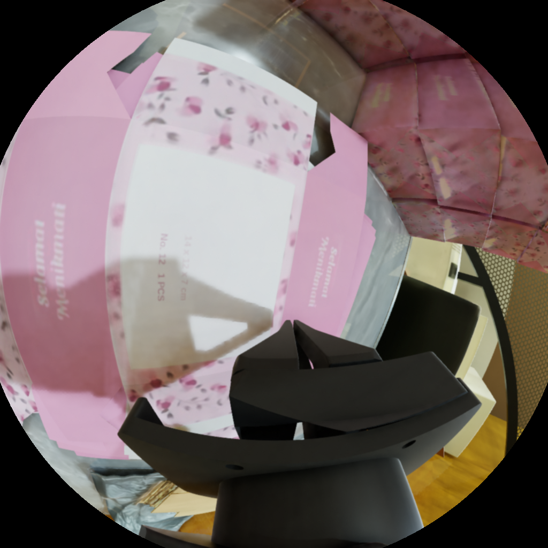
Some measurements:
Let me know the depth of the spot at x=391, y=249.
About 26.5 cm.
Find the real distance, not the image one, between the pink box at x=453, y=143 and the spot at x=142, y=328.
About 24.9 cm.
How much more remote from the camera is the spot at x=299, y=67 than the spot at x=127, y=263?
About 3.0 cm.
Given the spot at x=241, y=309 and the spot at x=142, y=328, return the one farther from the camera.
The spot at x=241, y=309.
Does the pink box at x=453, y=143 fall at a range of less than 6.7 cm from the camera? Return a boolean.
False
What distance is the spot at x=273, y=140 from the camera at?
About 10.5 cm.
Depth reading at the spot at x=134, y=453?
About 9.2 cm.
